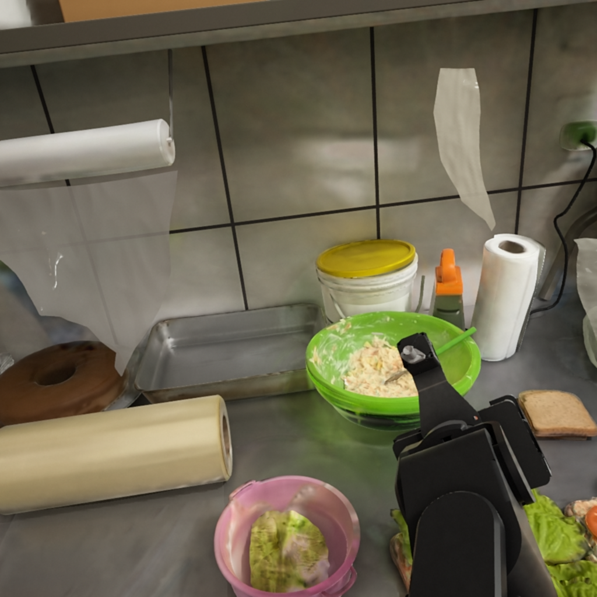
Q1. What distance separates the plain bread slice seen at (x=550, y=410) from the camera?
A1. Roughly 756mm

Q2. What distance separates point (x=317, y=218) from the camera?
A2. Roughly 1017mm

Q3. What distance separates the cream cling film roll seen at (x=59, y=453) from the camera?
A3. Roughly 656mm

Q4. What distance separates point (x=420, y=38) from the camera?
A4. Roughly 892mm

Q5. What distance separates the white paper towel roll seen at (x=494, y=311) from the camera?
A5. Roughly 859mm

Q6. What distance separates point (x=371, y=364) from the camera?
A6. Roughly 878mm

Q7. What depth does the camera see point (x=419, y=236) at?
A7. Roughly 1052mm

